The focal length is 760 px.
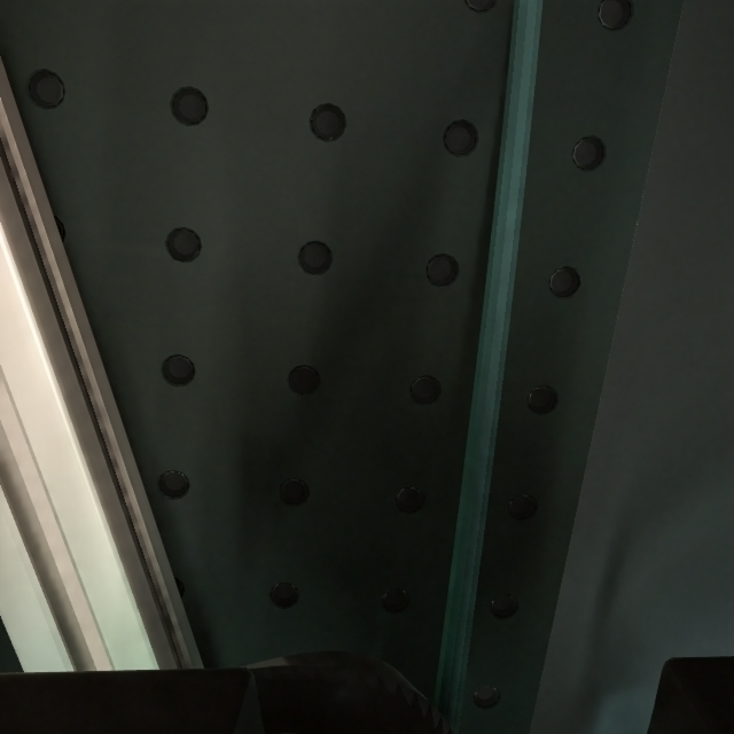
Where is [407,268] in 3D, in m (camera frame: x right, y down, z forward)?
(0.008, -0.019, 0.150)

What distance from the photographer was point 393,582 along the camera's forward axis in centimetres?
17.1

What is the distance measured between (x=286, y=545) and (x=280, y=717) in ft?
0.159

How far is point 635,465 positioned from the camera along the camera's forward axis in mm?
181

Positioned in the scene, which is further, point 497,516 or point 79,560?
point 497,516

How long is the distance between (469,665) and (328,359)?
0.083 metres

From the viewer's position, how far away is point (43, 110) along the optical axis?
13.7cm

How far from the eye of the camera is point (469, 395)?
159mm

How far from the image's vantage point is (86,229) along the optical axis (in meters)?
0.143

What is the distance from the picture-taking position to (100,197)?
0.142 meters

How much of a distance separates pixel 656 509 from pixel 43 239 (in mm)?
149

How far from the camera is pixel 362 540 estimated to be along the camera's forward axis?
167mm

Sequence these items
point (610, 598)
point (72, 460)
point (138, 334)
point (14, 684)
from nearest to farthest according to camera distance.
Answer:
point (14, 684)
point (72, 460)
point (138, 334)
point (610, 598)

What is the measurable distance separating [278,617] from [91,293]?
0.270ft

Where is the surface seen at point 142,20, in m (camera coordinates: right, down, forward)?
(-0.040, -0.061, 0.134)

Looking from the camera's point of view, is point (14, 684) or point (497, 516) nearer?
point (14, 684)

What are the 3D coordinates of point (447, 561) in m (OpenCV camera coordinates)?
(0.018, 0.044, 0.171)

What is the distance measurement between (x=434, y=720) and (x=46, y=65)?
131mm

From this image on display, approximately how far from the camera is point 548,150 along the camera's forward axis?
14.6 cm

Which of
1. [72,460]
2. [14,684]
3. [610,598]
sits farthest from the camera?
[610,598]

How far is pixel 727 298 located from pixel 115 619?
0.145m

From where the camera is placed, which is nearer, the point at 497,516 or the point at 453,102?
the point at 453,102

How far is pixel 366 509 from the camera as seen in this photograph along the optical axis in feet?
0.542
